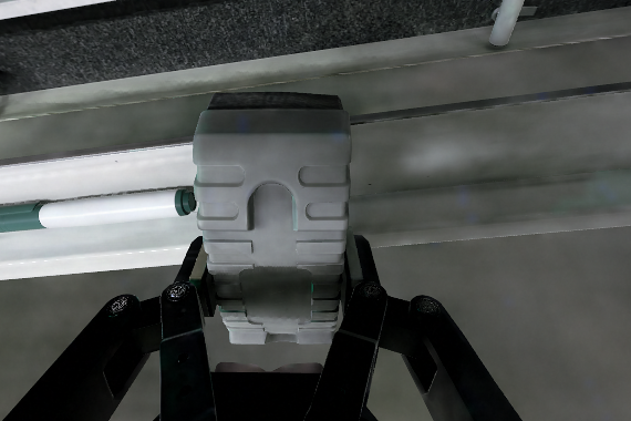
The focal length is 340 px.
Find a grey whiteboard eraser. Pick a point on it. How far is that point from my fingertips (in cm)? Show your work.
Where the fingertips would meet: pixel (281, 235), depth ≈ 16.9 cm
Grey whiteboard eraser: pixel (288, 147), depth ≈ 11.5 cm
Forward = object depth - fingertip depth = 11.5 - 16.9 = -5.4 cm
Right of the fingertips ≈ 0.5 cm
Down from the fingertips ≈ -3.8 cm
Total distance = √(forward² + right² + down²) = √((-5.4)² + 0.5² + (-3.8)²) = 6.6 cm
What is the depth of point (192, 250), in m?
0.148
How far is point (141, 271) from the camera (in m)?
0.556
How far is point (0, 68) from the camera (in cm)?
88.4
